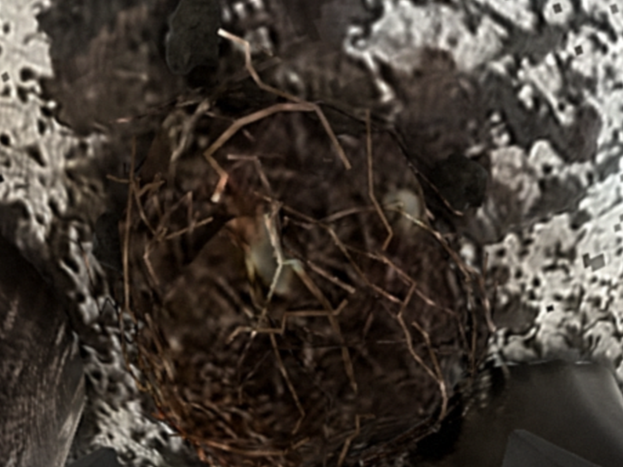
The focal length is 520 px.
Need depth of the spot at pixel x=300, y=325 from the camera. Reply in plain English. The z-distance from the camera to the spot at pixel x=300, y=325 is 146 millimeters.
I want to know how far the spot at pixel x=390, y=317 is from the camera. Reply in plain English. From the look of it, the spot at pixel x=390, y=317 is 151 millimeters from the camera.
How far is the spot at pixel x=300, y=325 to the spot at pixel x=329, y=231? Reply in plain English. In the real scene, the spot at pixel x=300, y=325 and the spot at pixel x=329, y=231 are separated by 29 millimeters, point to point.
